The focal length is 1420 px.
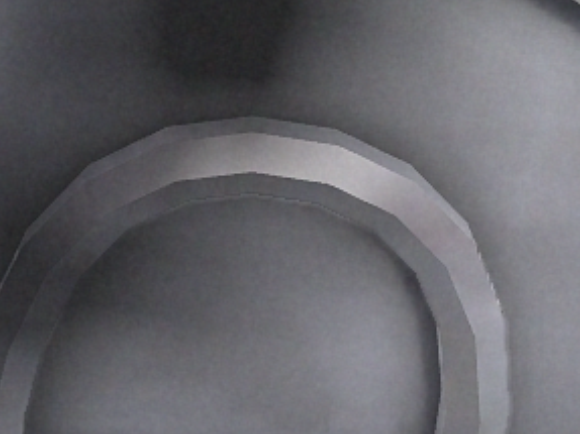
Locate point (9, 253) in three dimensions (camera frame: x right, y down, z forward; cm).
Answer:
(-0.9, 0.1, 4.7)

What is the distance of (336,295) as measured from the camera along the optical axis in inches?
1.88

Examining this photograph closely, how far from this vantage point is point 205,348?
1.91 inches

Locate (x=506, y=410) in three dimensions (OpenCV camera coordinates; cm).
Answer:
(0.7, 0.6, 4.8)

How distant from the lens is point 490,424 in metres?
0.048

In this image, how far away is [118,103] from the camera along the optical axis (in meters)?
0.044

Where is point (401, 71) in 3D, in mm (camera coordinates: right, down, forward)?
(3, -5, 44)

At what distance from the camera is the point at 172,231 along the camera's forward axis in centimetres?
4.6

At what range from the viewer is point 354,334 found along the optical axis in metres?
0.048

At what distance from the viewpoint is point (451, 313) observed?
46mm

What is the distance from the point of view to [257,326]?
0.158 feet

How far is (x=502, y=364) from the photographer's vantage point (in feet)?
0.154
